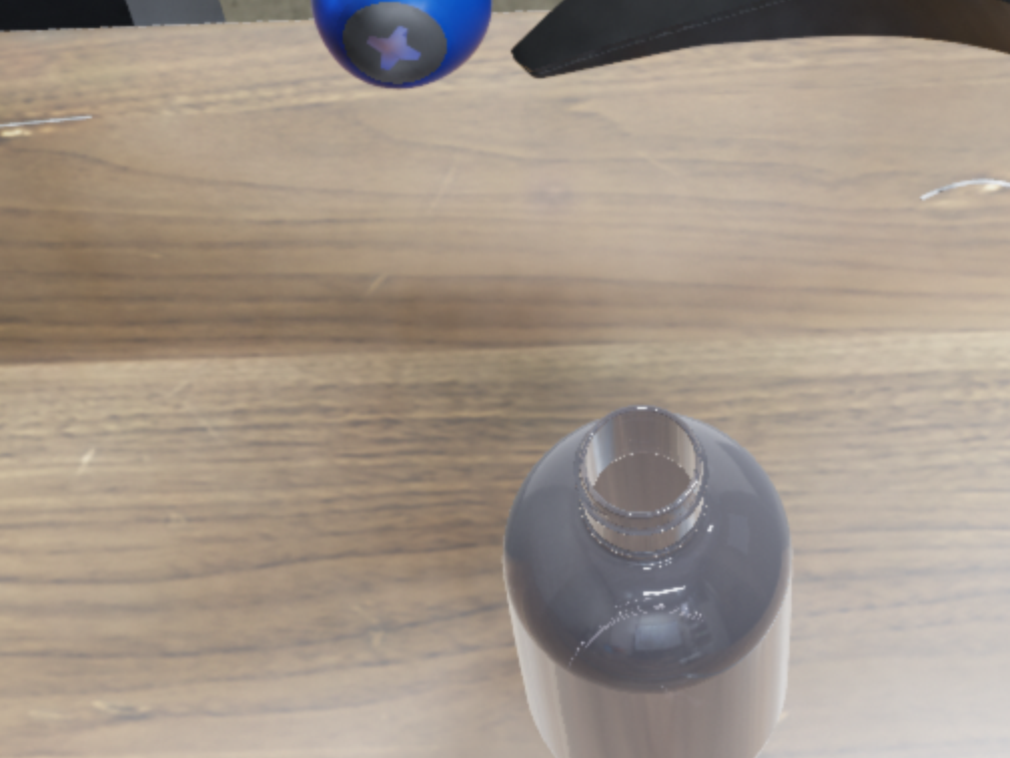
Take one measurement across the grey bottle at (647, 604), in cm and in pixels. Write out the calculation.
Physical span ≈ 6.0 cm
Opposite edges: (509, 604), (791, 604)
Span in the image = 791 - 509 = 282 px
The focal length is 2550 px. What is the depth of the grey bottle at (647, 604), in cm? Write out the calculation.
Distance = focal length · physical span / span in the image = 2550 · 6.0 / 282 = 54.3 cm
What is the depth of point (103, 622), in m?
0.643
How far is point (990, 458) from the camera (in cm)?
65.7
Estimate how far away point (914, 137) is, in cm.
71.2
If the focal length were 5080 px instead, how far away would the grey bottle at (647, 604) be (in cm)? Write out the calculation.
Distance = focal length · physical span / span in the image = 5080 · 6.0 / 282 = 108.1 cm
